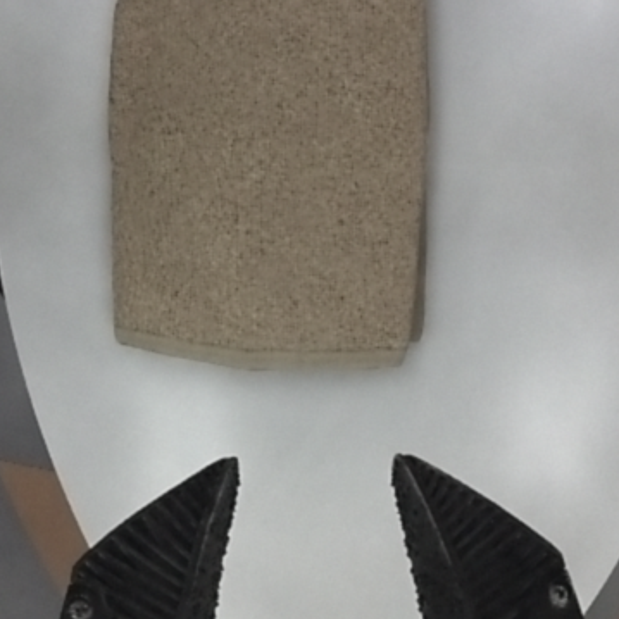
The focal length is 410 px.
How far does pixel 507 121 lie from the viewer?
0.22 metres

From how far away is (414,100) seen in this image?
0.664 feet

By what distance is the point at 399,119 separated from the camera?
20.3 centimetres

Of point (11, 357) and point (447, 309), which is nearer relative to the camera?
point (447, 309)

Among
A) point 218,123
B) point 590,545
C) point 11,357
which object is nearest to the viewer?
point 218,123

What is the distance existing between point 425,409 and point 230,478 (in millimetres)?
208

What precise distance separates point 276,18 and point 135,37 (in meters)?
0.09

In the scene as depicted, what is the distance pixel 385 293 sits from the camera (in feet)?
0.75

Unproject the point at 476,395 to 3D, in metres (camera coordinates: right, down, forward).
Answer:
(0.119, 0.059, 0.272)

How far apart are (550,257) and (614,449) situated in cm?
18.8

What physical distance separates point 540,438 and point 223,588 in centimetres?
33.4

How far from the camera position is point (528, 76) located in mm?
212

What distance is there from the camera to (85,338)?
280mm

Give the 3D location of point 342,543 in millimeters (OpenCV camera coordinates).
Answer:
(30, 202, 317)

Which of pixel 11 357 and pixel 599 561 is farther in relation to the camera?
pixel 11 357

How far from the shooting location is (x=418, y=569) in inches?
3.33

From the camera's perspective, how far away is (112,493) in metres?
0.32
